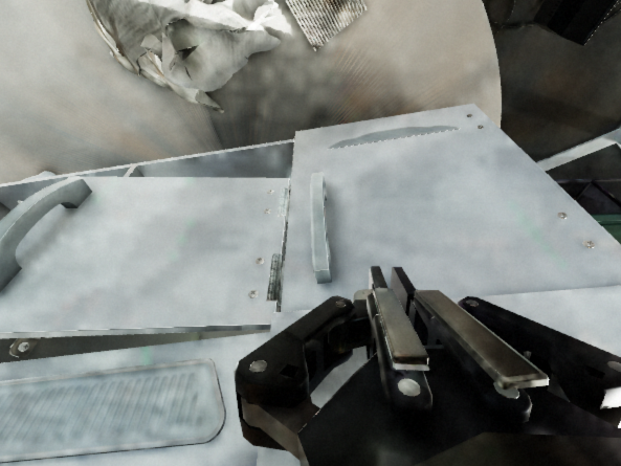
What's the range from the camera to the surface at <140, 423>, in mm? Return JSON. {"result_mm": 165}
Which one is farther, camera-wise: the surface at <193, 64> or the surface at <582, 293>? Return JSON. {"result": "surface at <193, 64>"}
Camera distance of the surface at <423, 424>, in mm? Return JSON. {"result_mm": 65}
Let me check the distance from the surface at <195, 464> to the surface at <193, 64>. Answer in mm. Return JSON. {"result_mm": 377}
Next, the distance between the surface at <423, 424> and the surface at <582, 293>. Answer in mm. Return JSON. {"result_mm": 168}
